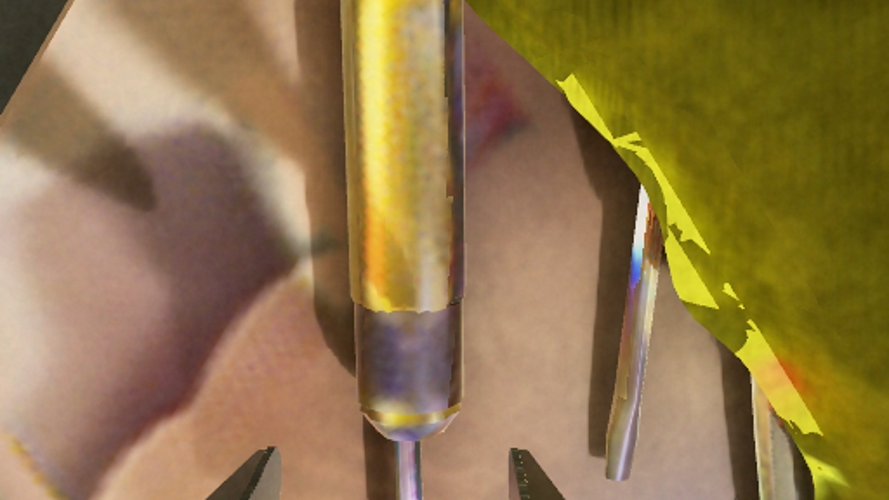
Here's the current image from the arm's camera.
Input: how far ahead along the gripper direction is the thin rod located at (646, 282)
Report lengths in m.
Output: 0.036 meters
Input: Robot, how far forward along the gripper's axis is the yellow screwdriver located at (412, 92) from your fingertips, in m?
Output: 0.028 meters
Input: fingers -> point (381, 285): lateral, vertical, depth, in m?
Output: 0.003 meters left, 0.016 meters up, 0.023 meters forward
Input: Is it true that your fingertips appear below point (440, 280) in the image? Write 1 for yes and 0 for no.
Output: 1
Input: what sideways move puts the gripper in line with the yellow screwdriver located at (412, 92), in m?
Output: 0.002 meters right
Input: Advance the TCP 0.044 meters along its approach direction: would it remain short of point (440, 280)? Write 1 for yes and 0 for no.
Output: 0
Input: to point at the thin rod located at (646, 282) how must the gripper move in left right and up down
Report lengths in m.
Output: 0.041 meters right, 0.011 meters up
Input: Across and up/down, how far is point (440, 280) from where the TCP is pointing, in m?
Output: 0.006 meters right, 0.016 meters up
